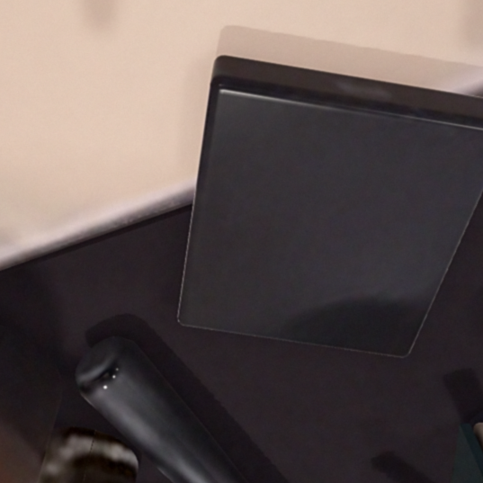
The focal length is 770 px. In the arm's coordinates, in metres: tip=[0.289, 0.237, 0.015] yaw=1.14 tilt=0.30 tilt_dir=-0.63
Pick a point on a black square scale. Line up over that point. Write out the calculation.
Black square scale: at (337, 207)
Going straight down, the gripper lands at: (245, 169)
Offset right in the picture ≈ 0.029 m
Offset up in the picture ≈ -0.013 m
Picture right, in the arm's axes = (cos(yaw), sin(yaw)) = (cos(1.14), sin(1.14)) = (0.418, 0.909)
Picture up, in the arm's axes = (-sin(yaw), cos(yaw)) = (-0.909, 0.418)
Move = offset right * picture right + offset up * picture up = 0.029 * (0.418, 0.909) + (-0.013) * (-0.909, 0.418) = (0.024, 0.021) m
Target = tip + move = (0.289, 0.237) + (0.024, 0.021) = (0.313, 0.258) m
Distance to move = sqrt(0.024^2 + 0.021^2) = 0.032 m
Lined up before the move (within 0.02 m)? 0.032 >= 0.02, so no
